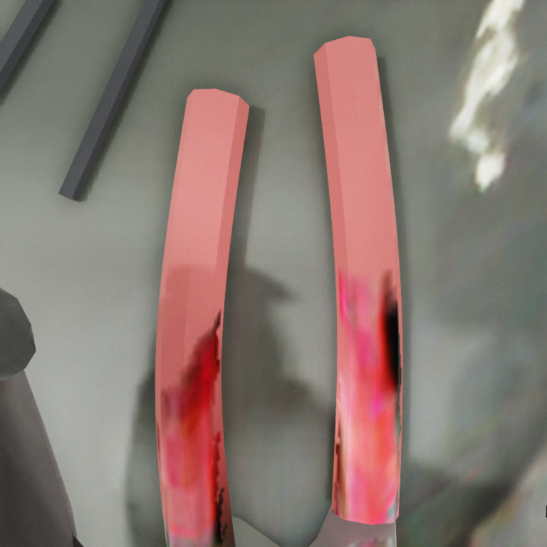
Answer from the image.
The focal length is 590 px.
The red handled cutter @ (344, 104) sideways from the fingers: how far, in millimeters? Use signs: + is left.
-9
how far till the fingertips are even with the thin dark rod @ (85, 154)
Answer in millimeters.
52
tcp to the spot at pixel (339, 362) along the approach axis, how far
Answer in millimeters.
17
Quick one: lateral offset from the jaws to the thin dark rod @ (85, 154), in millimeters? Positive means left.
48
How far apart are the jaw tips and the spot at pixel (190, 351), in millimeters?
29
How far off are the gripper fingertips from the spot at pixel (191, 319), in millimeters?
30
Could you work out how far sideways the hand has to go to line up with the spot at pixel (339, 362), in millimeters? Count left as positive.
-8
